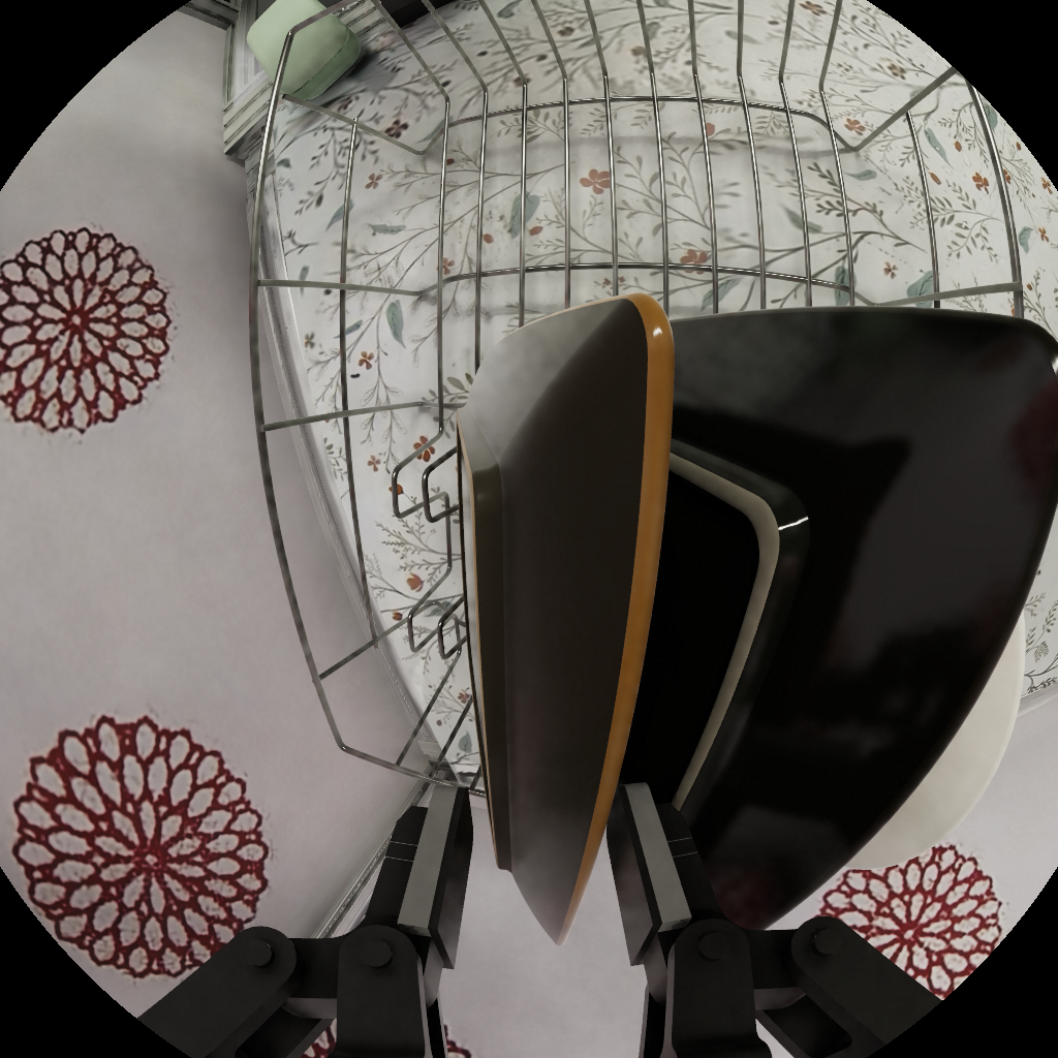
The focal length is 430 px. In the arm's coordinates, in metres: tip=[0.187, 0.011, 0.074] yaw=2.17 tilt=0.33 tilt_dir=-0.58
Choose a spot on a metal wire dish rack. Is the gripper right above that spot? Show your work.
Metal wire dish rack: pixel (312, 668)
Going straight down, the gripper lands at: (545, 818)
Gap right in the image ≈ -0.158 m
Gap up in the image ≈ -0.060 m, after correcting for the viewing angle (in raw pixels, the point is above the landing spot)
Image right, in the arm's axes = (cos(yaw), sin(yaw)) = (cos(2.17), sin(2.17)) = (-0.564, 0.826)
Image up, in the arm's axes = (-sin(yaw), cos(yaw)) = (-0.826, -0.564)
Move = gap right * image right + gap up * image up = -0.158 * (-0.564, 0.826) + (-0.060) * (-0.826, -0.564) = (0.139, -0.097) m
Goal = tip + move = (0.187, 0.011) + (0.139, -0.097) = (0.326, -0.086) m
Distance to move = sqrt(0.139^2 + (-0.097)^2) = 0.169 m
Lined up (within 0.02 m)? 0.169 >= 0.02, so no
